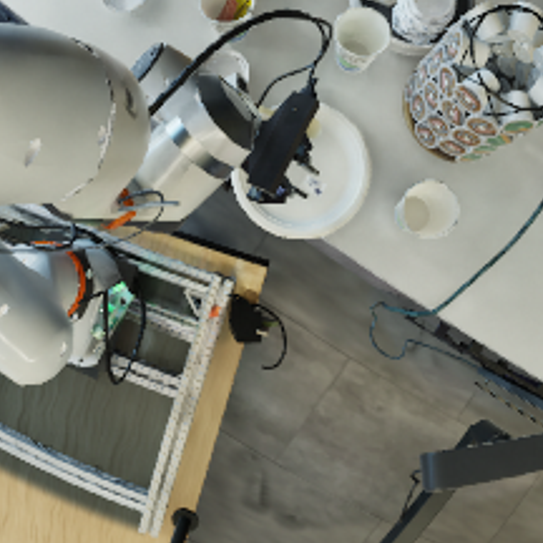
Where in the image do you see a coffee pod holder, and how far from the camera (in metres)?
(509, 61), 0.659 metres

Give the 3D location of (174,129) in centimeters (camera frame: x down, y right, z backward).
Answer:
(-14.3, -10.2, -51.0)

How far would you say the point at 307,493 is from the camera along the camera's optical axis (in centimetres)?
173.4

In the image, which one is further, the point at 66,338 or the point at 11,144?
the point at 66,338

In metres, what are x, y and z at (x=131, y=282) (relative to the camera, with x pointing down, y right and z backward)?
(0.025, -0.237, -0.862)

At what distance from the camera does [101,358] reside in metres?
0.864

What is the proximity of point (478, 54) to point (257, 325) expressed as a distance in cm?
55.5

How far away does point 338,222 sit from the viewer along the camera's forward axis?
2.657 ft

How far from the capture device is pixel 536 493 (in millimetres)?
1727

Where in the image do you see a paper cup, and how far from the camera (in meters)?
(433,219), 0.802 meters

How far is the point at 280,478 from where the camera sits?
1733mm

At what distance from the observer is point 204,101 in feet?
1.648

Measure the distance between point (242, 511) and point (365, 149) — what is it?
1.449m

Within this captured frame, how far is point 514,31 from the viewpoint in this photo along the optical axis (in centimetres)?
57.9

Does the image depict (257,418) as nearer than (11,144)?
No

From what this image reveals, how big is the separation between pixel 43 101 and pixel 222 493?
1.743 metres

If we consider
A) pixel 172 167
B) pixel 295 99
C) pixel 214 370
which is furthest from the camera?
pixel 214 370

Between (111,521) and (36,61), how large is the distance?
3.098 feet

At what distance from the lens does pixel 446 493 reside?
468 mm
